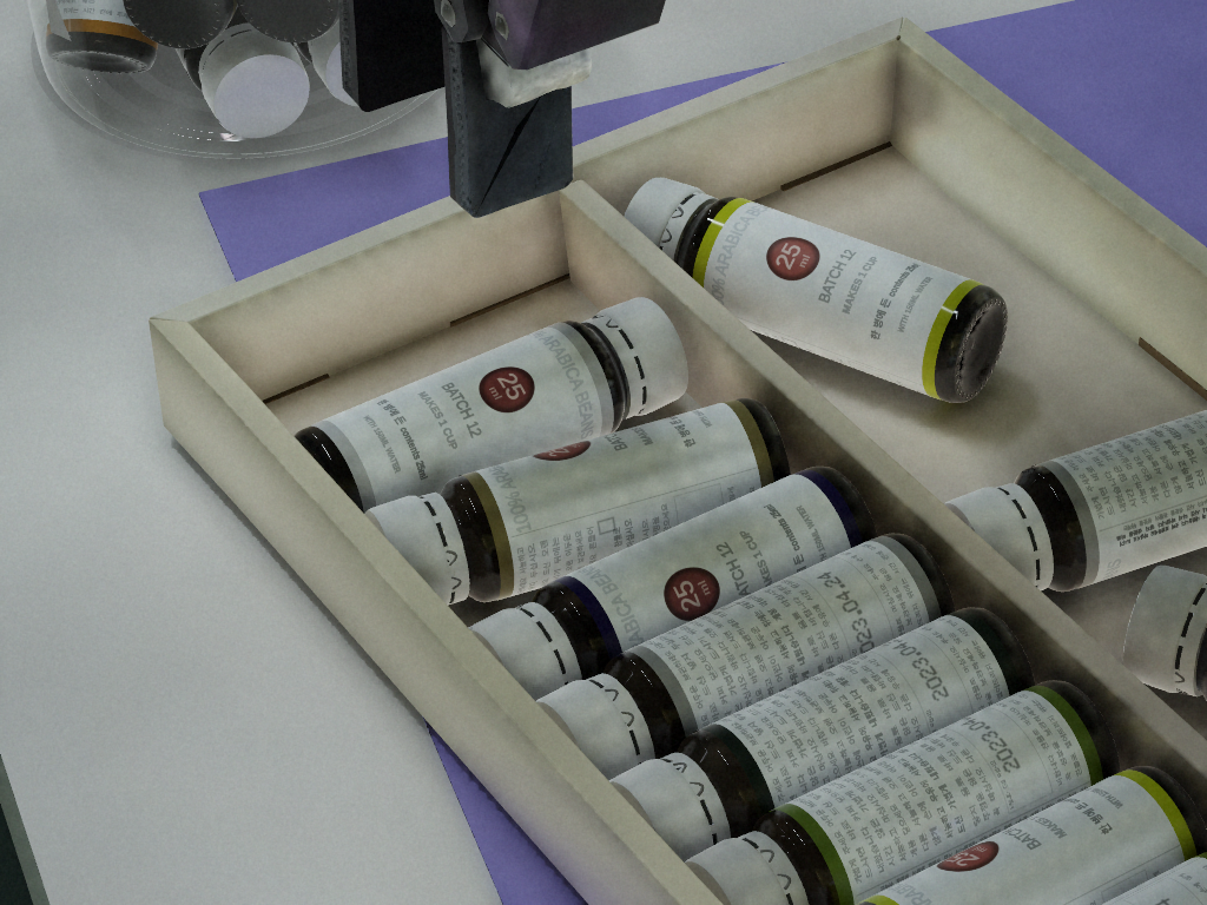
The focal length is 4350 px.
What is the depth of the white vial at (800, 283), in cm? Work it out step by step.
True size ~ 6.7 cm
Endpoints: (681, 241), (999, 355)
Size in pixels = sqrt((999 - 681)**2 + (355 - 241)**2) = 338 px
Depth = focal length * true size / size in pixels = 4350 * 6.7 / 338 = 86.2 cm
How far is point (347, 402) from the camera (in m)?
0.857
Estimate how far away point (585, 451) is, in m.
0.806
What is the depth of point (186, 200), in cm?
91.6
